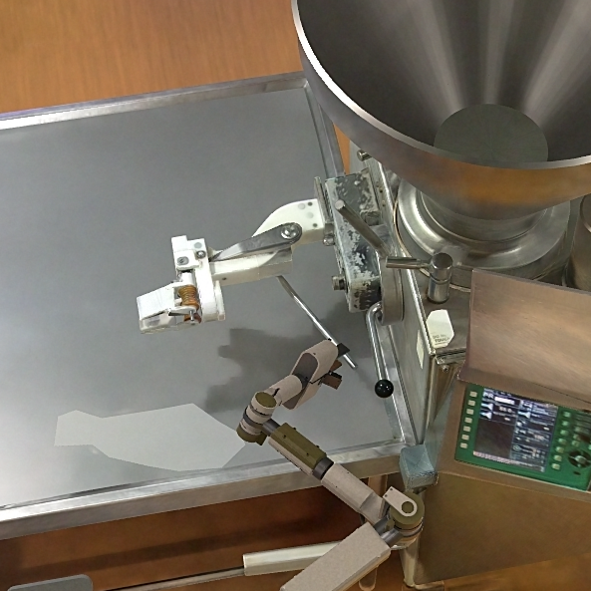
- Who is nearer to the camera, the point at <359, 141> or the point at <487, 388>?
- Checking the point at <359, 141> against the point at <487, 388>, the one with less depth is the point at <359, 141>.
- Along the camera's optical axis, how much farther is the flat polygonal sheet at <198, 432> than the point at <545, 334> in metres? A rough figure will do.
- The additional distance from the camera to the flat polygonal sheet at <198, 432>, beyond the point at <545, 334>, is 0.5 metres.
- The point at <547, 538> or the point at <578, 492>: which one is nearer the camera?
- Of the point at <578, 492> and the point at <547, 538>, the one nearer the lens is the point at <578, 492>.
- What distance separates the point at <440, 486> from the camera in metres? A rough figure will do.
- The point at <440, 486> sits 3.8 metres from the camera.
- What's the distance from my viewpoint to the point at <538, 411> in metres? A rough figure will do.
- The depth at the point at <538, 411> is 3.4 metres.
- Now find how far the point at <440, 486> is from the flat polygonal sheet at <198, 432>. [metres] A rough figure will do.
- The actual distance between the flat polygonal sheet at <198, 432> and the point at <440, 486> is close to 0.6 metres.
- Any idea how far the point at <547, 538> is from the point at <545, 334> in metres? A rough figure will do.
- Going straight from the point at <547, 538> to the point at <545, 334> covers 1.2 metres.
